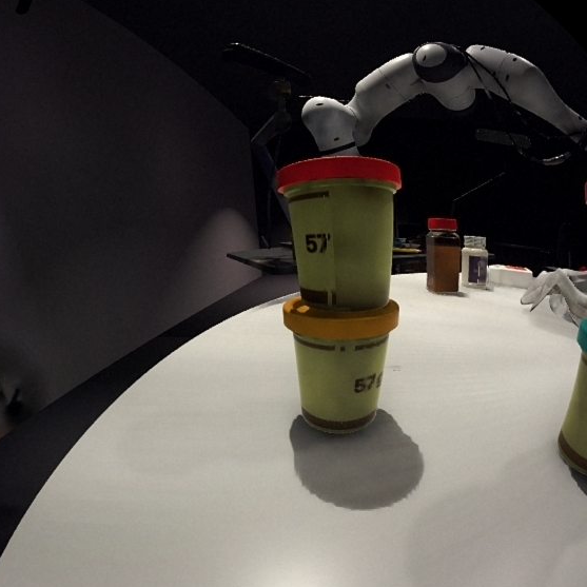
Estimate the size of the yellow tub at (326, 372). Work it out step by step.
Actual size ≈ 3.7 cm
Opposite edges: (298, 382), (382, 382)
Size in the image = 382 - 298 = 84 px
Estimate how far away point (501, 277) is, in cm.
39.5
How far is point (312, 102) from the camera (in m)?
0.56
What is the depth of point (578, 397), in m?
0.07
